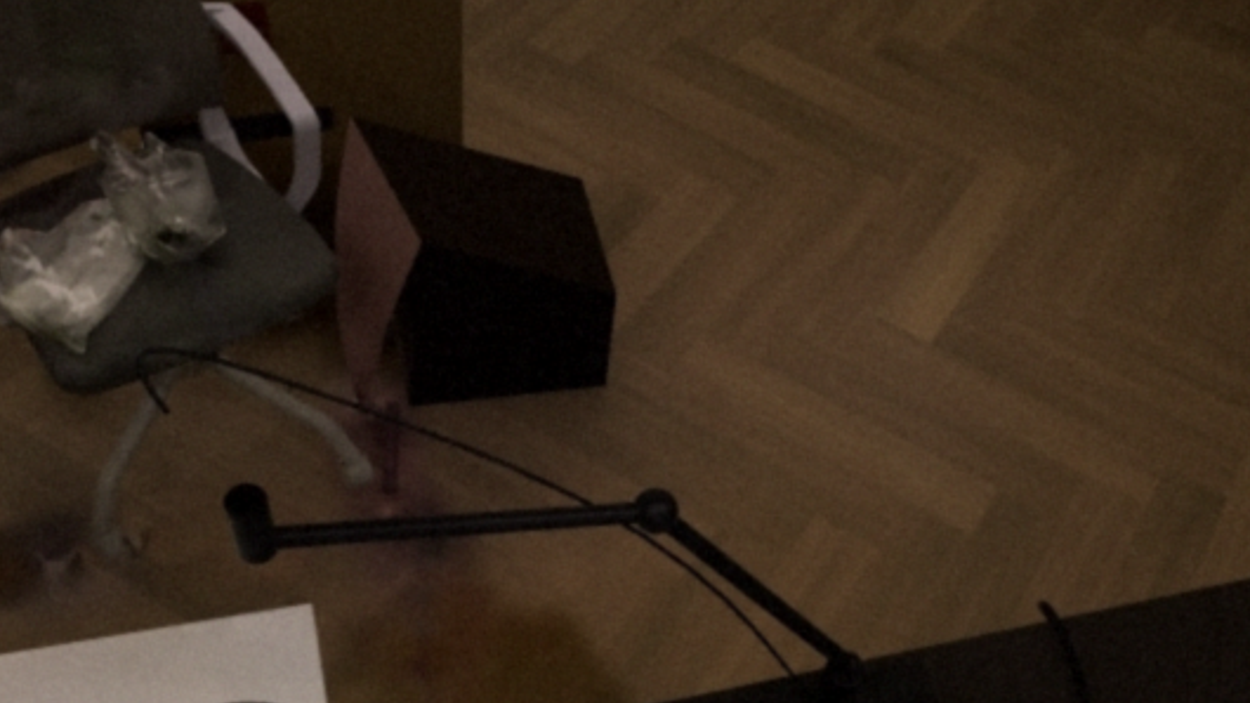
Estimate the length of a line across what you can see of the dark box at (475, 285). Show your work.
Physical size ≈ 46.8 cm
Opposite edges: (475, 151), (475, 398)
Size in the image = 398 - 151 = 247 px
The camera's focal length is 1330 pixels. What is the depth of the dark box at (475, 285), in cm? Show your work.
Depth = focal length · physical size / size in the image = 1330 · 46.8 / 247 = 252.0 cm
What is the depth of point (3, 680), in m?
1.41
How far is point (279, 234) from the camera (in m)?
2.21
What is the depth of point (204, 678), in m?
1.44
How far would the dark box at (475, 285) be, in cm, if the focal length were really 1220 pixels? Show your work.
Depth = focal length · physical size / size in the image = 1220 · 46.8 / 247 = 231.2 cm
